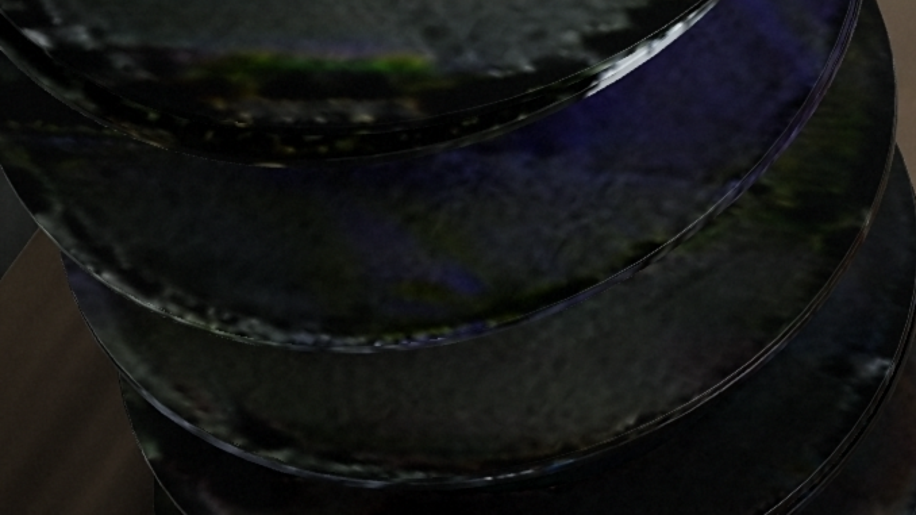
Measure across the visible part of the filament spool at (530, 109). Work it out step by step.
Actual size ≈ 18.3 cm
Opposite edges: (35, 221), (844, 39)
Size in the image = √((844 - 35)² + (221 - 39)²) = 829 px
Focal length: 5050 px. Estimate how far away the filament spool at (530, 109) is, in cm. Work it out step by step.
Depth = focal length · actual size / size in the image = 5050 · 18.3 / 829 = 111.5 cm
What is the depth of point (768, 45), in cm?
111.7
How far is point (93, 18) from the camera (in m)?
1.057
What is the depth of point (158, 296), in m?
1.095
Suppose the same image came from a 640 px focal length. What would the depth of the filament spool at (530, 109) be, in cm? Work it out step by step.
Depth = focal length · actual size / size in the image = 640 · 18.3 / 829 = 14.1 cm
